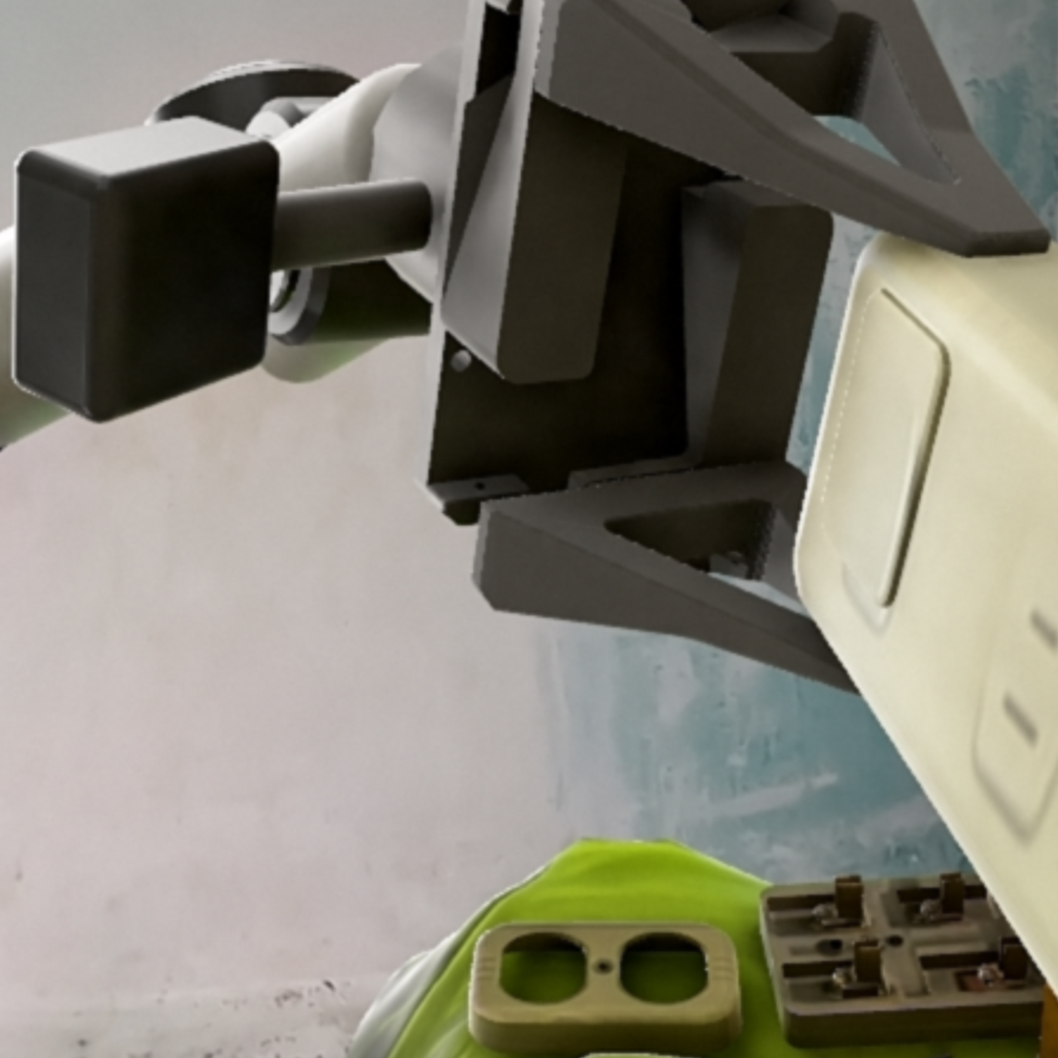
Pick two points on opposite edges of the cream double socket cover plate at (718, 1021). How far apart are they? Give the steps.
Physical span: about 8.4 cm
Edges: (471, 989), (738, 989)
Span in pixels = 738 - 471 = 267 px
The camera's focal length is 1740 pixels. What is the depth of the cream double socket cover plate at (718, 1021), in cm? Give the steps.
Depth = focal length * physical span / span in pixels = 1740 * 8.4 / 267 = 54.7 cm
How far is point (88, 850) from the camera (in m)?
1.863
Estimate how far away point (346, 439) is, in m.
1.657
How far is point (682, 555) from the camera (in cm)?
31.3
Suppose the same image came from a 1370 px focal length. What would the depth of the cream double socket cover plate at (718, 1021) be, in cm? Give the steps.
Depth = focal length * physical span / span in pixels = 1370 * 8.4 / 267 = 43.1 cm
